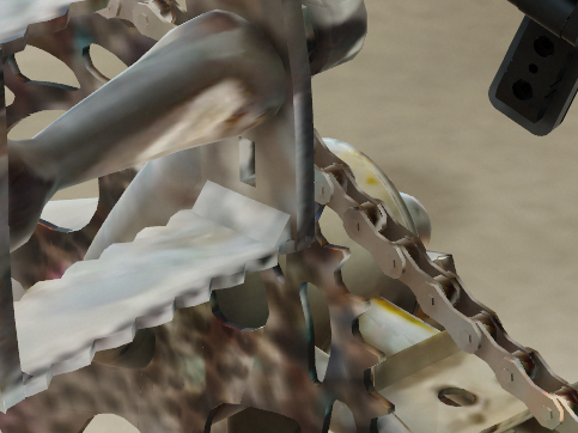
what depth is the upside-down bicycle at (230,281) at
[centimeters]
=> Around 77.8cm.
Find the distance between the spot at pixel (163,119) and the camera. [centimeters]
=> Around 76.0cm.
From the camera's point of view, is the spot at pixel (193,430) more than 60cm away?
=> Yes.
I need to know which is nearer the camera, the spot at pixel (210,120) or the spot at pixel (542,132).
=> The spot at pixel (210,120).
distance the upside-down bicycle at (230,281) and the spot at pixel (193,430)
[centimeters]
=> Around 16.3cm.
